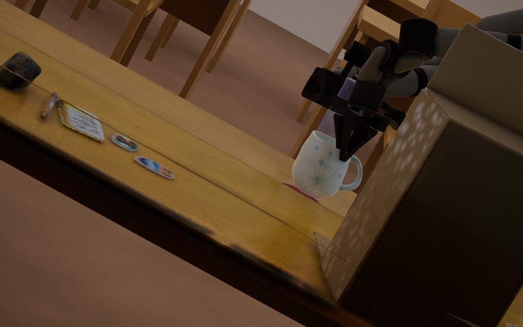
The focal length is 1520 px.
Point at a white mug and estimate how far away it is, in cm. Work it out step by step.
Position in the image: (312, 169)
Edge pixels: (297, 155), (358, 185)
Size in pixels = sqrt((358 - 297)^2 + (185 - 155)^2) = 68 px
Physical size ≈ 12.5 cm
Distance = focal length * physical size / size in pixels = 1520 * 12.5 / 68 = 279.4 cm
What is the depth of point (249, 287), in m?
2.557
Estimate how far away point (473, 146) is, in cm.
202.5
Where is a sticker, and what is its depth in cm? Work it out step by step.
Position in the image: (125, 141)
Edge pixels: (109, 134), (138, 149)
Size in pixels = sqrt((138 - 109)^2 + (149 - 134)^2) = 33 px
Physical size ≈ 4.8 cm
Distance = focal length * physical size / size in pixels = 1520 * 4.8 / 33 = 221.1 cm
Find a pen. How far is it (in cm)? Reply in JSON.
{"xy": [48, 104], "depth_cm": 221.6}
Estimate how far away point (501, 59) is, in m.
2.136
